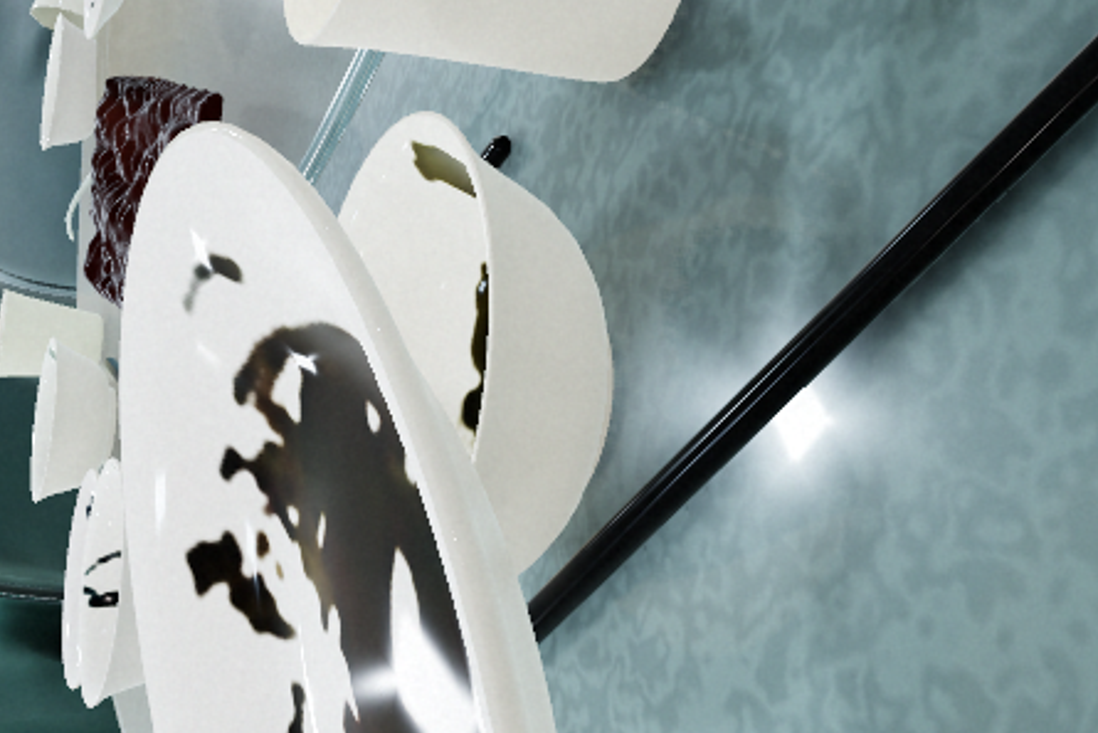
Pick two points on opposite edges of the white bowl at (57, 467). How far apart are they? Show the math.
True size ≈ 9.4 cm
Opposite edges: (67, 490), (82, 355)
Apparent size = √((82 − 67)² + (490 − 355)²) = 136 px
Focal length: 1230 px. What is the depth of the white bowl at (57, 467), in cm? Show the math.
Distance from the camera = focal length × true size / apparent size = 1230 × 9.4 / 136 = 85.0 cm
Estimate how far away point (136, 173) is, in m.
0.618
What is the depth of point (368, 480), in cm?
15.1
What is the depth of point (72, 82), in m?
1.039
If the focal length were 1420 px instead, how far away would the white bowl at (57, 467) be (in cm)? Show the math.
Distance from the camera = focal length × true size / apparent size = 1420 × 9.4 / 136 = 98.1 cm
